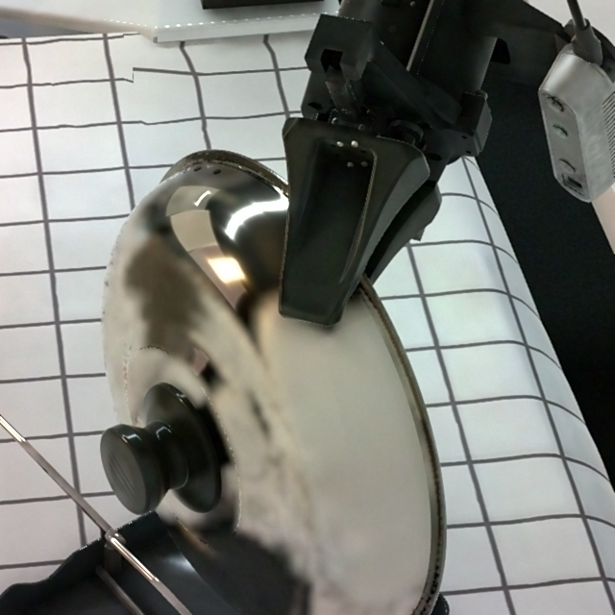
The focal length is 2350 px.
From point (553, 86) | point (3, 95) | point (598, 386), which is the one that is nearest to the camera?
point (553, 86)

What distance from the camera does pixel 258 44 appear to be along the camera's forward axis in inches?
54.11

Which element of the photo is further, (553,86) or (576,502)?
(576,502)

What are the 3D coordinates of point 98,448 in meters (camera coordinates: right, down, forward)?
(-0.101, 0.068, 1.137)

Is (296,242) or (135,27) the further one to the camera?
(135,27)

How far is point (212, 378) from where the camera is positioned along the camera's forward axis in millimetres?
897

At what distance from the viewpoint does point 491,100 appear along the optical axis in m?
2.55

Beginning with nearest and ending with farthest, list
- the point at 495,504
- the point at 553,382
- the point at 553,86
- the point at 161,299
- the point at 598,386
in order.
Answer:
the point at 553,86, the point at 161,299, the point at 495,504, the point at 553,382, the point at 598,386

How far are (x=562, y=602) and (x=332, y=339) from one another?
0.899 feet

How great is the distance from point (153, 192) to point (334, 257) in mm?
111

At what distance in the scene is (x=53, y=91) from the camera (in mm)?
1334

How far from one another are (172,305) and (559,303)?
4.715 feet

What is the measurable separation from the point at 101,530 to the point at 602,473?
263 mm

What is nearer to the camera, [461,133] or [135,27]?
[461,133]

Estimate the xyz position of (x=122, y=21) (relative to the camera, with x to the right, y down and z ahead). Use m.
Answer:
(-0.109, -0.169, 1.388)

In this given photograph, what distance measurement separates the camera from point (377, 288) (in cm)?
122.7

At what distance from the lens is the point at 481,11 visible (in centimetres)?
88.1

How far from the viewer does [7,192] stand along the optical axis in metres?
1.27

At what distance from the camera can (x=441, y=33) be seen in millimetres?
876

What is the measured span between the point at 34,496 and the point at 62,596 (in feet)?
0.21

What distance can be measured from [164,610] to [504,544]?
0.16 metres

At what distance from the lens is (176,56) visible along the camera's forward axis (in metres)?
1.36

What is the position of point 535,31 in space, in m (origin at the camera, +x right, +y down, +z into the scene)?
(0.085, -0.103, 0.874)
